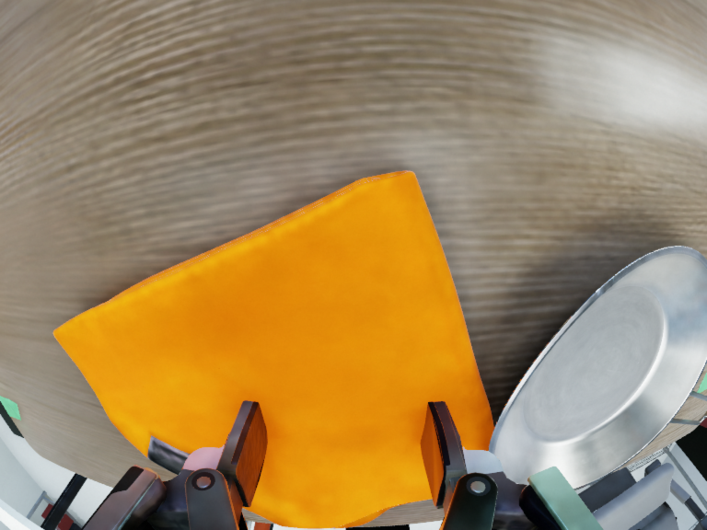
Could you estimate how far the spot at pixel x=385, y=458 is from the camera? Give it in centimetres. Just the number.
11.6
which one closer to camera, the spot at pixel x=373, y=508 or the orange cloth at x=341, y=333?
orange cloth at x=341, y=333
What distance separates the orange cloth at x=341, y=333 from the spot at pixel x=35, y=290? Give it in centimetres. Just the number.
15.9
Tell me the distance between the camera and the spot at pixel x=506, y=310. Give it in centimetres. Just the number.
11.0
